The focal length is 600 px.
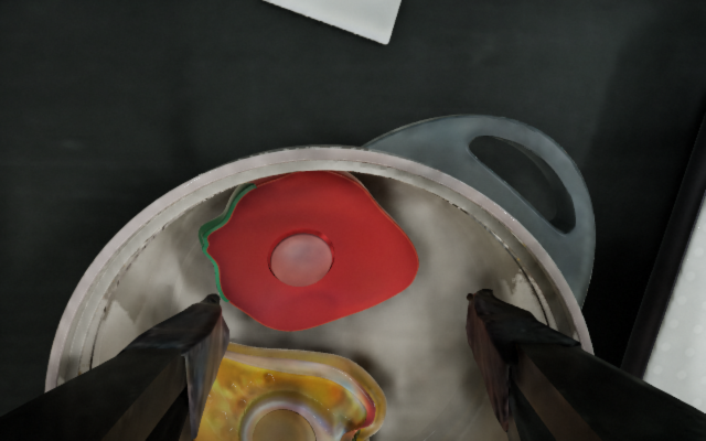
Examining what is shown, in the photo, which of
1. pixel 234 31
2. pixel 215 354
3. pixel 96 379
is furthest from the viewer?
pixel 234 31

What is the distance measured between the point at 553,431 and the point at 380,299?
64 millimetres

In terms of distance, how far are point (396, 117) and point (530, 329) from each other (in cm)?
7.3

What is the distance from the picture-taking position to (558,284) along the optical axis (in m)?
0.122

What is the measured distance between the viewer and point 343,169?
0.395ft

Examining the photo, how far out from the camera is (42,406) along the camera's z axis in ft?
0.322

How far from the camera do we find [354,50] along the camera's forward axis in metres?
0.169

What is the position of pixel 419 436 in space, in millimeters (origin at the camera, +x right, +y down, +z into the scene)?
(21, 67, 187)

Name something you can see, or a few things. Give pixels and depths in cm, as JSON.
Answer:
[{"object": "small red fruit", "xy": [311, 246], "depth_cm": 14.9}]

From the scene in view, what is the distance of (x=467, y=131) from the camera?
0.412ft

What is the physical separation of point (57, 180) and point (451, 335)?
0.408 feet

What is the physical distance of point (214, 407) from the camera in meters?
0.168

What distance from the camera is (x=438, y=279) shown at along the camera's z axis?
17.8 cm

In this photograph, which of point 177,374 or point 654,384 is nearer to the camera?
point 177,374

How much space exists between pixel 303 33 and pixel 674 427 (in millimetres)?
130

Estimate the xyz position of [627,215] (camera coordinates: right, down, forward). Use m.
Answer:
(0.081, -0.001, 0.179)

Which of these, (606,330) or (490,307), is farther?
(606,330)

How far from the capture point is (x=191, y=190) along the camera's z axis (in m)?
0.116
